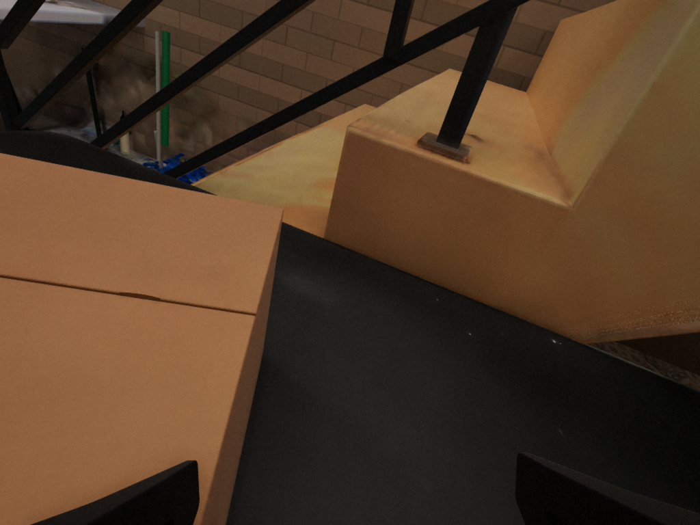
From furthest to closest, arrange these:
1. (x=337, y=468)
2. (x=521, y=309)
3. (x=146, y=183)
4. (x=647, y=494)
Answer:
1. (x=521, y=309)
2. (x=647, y=494)
3. (x=337, y=468)
4. (x=146, y=183)

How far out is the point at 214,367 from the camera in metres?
0.163

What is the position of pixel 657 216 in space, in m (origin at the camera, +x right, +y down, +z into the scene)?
(0.354, -0.053, 0.426)

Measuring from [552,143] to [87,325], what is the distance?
72.6 centimetres

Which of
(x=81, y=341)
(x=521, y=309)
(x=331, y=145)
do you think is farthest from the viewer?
(x=331, y=145)

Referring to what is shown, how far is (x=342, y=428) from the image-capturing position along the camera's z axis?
0.346 meters

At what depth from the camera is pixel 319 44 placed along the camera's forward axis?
5.157ft

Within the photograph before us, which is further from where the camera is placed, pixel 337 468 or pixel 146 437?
pixel 337 468

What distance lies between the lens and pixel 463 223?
19.99 inches

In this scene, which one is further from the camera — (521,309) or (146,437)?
(521,309)

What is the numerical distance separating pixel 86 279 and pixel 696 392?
0.711 meters

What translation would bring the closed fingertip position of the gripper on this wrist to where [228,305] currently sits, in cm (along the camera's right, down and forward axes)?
(-6.6, -3.8, 9.0)

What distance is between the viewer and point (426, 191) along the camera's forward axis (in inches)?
19.81

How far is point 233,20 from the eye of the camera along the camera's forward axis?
1.642 metres

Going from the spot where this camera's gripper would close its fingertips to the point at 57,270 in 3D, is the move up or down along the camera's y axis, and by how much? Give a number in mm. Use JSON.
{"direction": "up", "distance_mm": 57}

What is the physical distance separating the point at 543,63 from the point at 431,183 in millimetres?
1083

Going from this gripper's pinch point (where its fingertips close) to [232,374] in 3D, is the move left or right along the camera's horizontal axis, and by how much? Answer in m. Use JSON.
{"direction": "left", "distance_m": 0.054}

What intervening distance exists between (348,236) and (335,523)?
15.12 inches

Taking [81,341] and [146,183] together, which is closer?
[81,341]

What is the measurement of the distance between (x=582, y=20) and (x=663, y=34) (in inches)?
25.69

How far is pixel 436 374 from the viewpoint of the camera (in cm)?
42.4

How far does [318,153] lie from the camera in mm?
1015

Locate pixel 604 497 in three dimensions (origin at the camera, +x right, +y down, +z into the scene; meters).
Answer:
(0.047, 0.044, 0.068)

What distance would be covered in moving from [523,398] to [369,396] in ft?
0.614

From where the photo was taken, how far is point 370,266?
0.566m

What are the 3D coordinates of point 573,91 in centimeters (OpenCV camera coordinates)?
(39.7, -30.2, 65.4)

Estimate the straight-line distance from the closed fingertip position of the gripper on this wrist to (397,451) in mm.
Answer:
266
